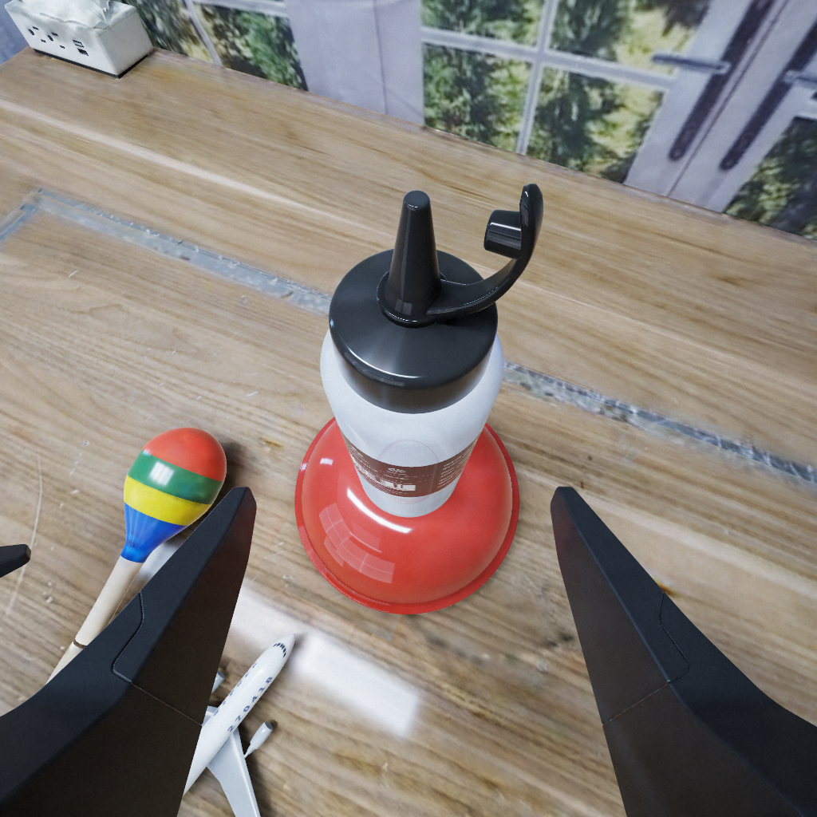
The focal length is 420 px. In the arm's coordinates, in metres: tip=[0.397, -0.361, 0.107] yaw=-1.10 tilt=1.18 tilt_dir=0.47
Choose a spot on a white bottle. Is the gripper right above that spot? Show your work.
White bottle: pixel (398, 475)
Going straight down, the gripper lands at: (405, 546)
Error right in the image ≈ -0.002 m
Error up in the image ≈ 0.016 m
Image right, in the arm's axes = (cos(yaw), sin(yaw)) = (cos(-1.10), sin(-1.10)) = (0.454, -0.891)
Image up, in the arm's axes = (-sin(yaw), cos(yaw)) = (0.891, 0.454)
Move = error right * image right + error up * image up = -0.002 * (0.454, -0.891) + 0.016 * (0.891, 0.454) = (0.013, 0.009) m
Target = tip + move = (0.397, -0.361) + (0.013, 0.009) = (0.410, -0.352) m
Length of the move = sqrt(0.013^2 + 0.009^2) = 0.016 m
Lined up (within 0.02 m)? 0.016 < 0.02, so yes
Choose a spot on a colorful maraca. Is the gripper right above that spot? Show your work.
Colorful maraca: pixel (195, 479)
Going straight down, the gripper lands at: (405, 546)
Error right in the image ≈ -0.136 m
Error up in the image ≈ 0.042 m
Image right, in the arm's axes = (cos(yaw), sin(yaw)) = (cos(-1.10), sin(-1.10)) = (0.454, -0.891)
Image up, in the arm's axes = (-sin(yaw), cos(yaw)) = (0.891, 0.454)
Move = error right * image right + error up * image up = -0.136 * (0.454, -0.891) + 0.042 * (0.891, 0.454) = (-0.024, 0.140) m
Target = tip + move = (0.397, -0.361) + (-0.024, 0.140) = (0.373, -0.221) m
Length of the move = sqrt((-0.024)^2 + 0.140^2) = 0.142 m
Lined up (within 0.02 m)? 0.142 >= 0.02, so no
